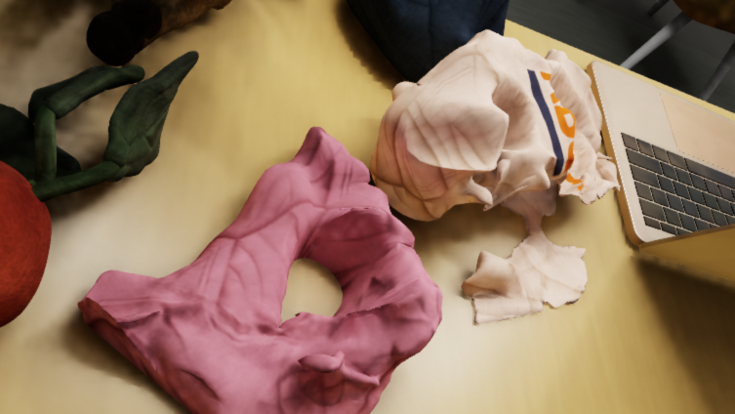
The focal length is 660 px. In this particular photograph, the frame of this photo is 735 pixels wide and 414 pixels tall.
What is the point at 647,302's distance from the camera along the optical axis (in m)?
0.532

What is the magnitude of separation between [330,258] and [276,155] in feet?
0.264

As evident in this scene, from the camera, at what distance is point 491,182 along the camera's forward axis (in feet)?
1.406

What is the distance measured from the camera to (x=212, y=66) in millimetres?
439

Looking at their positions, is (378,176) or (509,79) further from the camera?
(378,176)

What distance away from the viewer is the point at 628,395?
468 mm

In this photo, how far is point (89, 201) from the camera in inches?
13.68

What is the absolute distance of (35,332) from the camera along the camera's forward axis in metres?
0.300

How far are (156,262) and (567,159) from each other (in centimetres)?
26.9

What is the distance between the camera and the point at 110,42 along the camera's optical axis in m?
0.365

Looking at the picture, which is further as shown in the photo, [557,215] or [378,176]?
[557,215]

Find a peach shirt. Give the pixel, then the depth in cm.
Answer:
[490,131], 39.1 cm

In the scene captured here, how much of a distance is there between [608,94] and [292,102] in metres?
0.342

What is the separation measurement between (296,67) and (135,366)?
0.822ft

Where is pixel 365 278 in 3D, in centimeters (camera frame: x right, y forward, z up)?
(-0.1, 38.4, -4.2)

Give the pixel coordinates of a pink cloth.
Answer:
(180,331)

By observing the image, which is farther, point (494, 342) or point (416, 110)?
point (494, 342)

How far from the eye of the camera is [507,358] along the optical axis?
432 millimetres

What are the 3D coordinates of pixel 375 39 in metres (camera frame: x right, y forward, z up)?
(0.006, 0.520, 0.131)
